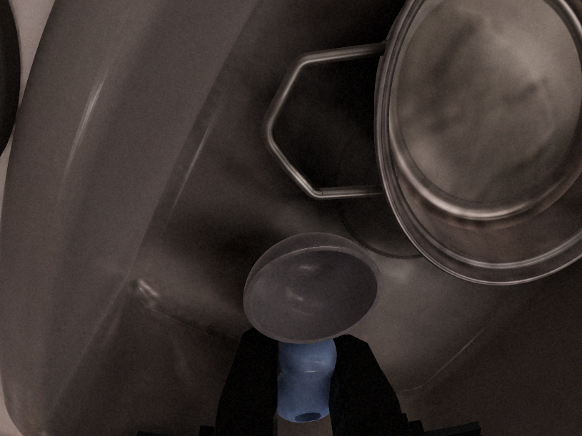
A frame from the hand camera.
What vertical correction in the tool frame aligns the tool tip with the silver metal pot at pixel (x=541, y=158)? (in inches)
It's 2.7 in up.

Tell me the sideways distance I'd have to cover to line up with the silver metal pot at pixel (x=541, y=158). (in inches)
Probably 3.3 in right.

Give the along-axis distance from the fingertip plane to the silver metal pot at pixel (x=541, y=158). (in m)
0.016 m or so.

